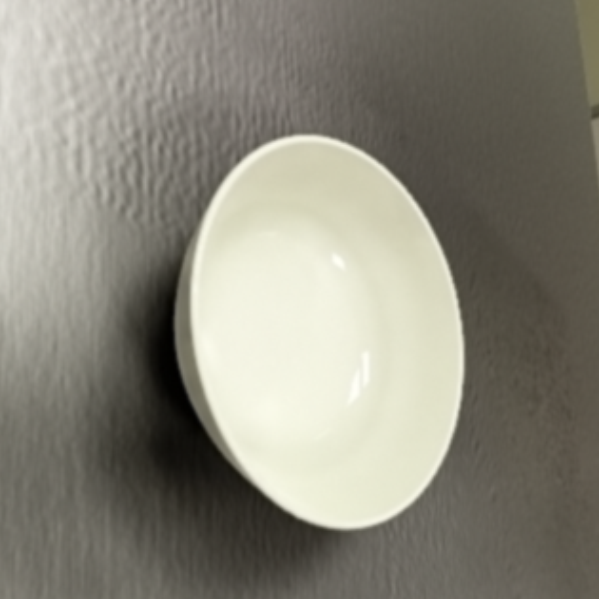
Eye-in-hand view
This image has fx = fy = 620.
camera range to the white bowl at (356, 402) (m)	0.26
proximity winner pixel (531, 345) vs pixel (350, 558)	pixel (350, 558)
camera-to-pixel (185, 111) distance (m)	0.25
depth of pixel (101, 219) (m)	0.22
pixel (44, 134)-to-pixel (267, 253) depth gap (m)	0.04
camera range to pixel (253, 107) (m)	0.27
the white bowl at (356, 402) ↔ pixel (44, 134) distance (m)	0.16
